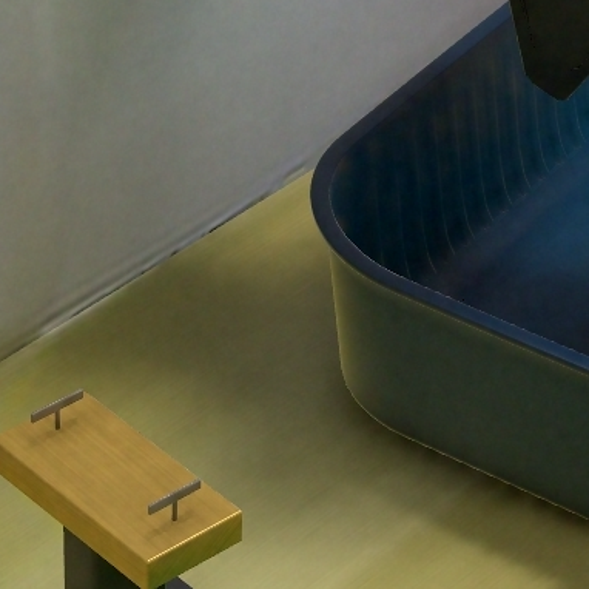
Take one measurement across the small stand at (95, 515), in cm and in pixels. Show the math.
True size ≈ 3.5 cm
Edge pixels: (63, 558), (152, 442)
Size in the image = √((152 - 63)² + (558 - 442)²) = 146 px
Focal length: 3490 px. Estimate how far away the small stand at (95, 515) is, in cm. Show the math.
Distance = focal length · true size / size in the image = 3490 · 3.5 / 146 = 83.7 cm
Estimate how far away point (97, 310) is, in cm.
98.9
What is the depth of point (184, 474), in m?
0.830
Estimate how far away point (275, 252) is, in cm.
101.1
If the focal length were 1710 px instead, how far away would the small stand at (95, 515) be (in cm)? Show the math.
Distance = focal length · true size / size in the image = 1710 · 3.5 / 146 = 41.0 cm
